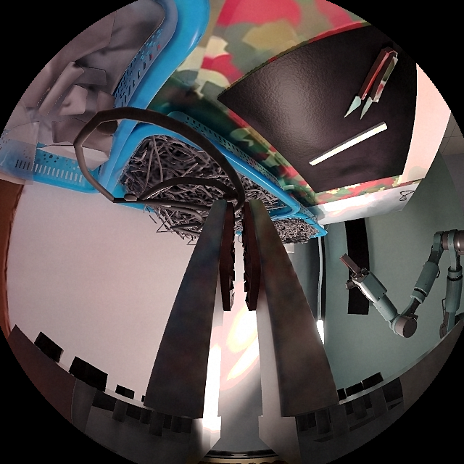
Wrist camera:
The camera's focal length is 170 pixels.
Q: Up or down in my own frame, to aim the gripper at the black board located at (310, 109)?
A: up
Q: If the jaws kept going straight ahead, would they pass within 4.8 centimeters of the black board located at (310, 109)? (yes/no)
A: no
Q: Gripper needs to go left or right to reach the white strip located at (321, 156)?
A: right
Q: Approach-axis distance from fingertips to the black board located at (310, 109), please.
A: about 12 centimeters
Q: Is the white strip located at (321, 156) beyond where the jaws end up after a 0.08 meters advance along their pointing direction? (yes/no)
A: yes
